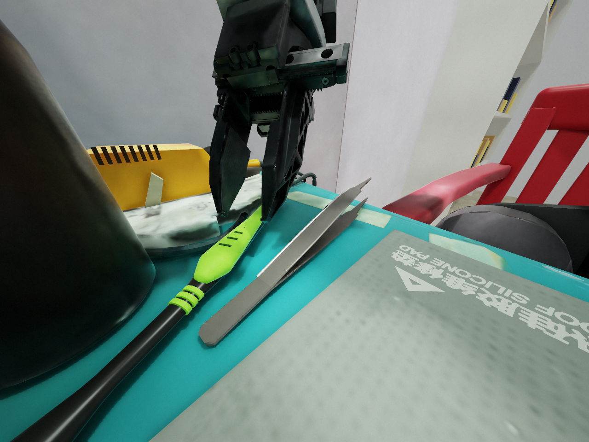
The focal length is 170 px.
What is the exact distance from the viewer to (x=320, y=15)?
0.106 meters

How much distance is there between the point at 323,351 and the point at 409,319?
0.120ft

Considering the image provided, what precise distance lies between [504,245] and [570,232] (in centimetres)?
6.2

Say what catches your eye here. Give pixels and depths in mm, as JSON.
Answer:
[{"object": "silver tweezers", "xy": [284, 265], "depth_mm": 85}, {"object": "red chair", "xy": [566, 110], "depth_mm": 393}]

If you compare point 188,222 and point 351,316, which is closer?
point 351,316

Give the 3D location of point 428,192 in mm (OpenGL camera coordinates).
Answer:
(294, 63, -375)

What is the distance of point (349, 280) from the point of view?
84 mm

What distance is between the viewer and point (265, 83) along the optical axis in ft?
0.314

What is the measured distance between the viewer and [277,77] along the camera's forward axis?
9.2 cm

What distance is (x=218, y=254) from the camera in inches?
3.12

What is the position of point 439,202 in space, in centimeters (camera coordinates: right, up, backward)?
(28.6, 3.7, -33.8)

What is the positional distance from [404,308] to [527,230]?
0.159 meters

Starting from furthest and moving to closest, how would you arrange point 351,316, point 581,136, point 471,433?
point 581,136 > point 351,316 > point 471,433

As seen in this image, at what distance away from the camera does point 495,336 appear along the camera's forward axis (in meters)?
0.061

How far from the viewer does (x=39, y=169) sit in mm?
45

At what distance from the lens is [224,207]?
102 mm

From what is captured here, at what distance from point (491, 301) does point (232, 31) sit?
0.572 ft

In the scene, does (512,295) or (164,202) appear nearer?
(512,295)
